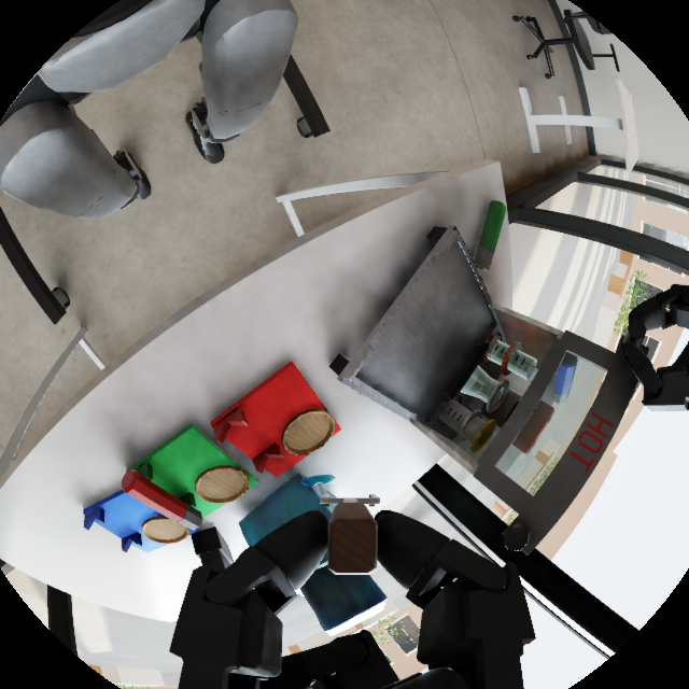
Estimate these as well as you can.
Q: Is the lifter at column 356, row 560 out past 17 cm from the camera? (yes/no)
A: No
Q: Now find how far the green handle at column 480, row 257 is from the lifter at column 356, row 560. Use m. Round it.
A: 0.27
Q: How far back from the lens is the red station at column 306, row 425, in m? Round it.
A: 0.23
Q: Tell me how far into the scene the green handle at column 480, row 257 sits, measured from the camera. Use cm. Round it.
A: 25
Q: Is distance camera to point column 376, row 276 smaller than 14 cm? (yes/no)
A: No
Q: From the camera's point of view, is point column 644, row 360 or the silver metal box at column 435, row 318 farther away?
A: silver metal box at column 435, row 318
